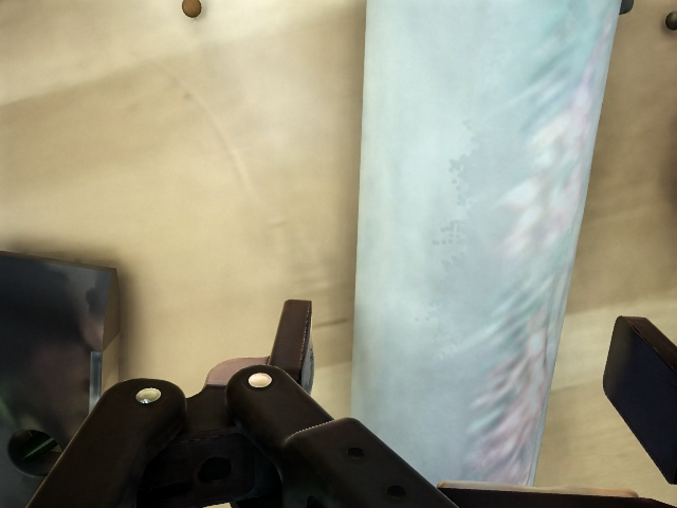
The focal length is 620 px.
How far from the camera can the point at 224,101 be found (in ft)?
0.59

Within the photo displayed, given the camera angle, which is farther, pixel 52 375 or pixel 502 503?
pixel 52 375

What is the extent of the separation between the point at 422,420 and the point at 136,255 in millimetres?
103

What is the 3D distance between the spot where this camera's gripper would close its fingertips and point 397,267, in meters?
0.03

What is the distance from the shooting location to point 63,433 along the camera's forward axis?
200 mm

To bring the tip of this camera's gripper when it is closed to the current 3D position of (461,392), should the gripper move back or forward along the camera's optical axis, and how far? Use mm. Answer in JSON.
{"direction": "back", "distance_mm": 20}

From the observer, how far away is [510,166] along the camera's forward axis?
0.423 ft

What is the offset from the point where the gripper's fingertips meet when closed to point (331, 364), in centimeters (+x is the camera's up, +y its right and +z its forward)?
(-1.8, -3.3, 4.0)

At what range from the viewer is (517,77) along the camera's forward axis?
12.3 centimetres

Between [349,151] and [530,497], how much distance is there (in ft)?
0.38

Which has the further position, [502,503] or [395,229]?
[395,229]

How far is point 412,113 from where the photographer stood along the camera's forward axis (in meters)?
0.14

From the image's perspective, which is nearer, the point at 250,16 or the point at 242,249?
the point at 250,16

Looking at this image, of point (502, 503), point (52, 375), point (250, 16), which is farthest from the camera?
point (52, 375)

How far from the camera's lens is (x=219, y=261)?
196 mm

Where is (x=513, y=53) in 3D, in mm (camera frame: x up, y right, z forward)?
(39, 34, 122)

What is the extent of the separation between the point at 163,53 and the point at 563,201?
0.380ft

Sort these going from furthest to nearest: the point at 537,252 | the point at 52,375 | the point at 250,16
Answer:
the point at 52,375, the point at 250,16, the point at 537,252

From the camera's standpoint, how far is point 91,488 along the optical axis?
0.275 feet

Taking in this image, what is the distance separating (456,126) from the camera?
5.10 inches

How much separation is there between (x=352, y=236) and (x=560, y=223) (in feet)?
0.23

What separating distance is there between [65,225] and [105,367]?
0.05 meters

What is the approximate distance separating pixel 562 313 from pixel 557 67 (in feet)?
0.20

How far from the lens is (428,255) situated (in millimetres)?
140

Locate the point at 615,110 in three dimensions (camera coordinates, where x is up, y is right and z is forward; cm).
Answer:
(4.1, 7.9, 17.8)

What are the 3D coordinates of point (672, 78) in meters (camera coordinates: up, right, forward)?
(0.049, 0.093, 0.175)

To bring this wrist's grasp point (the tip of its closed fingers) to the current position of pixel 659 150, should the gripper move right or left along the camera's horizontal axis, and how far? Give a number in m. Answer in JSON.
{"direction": "right", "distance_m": 0.063}
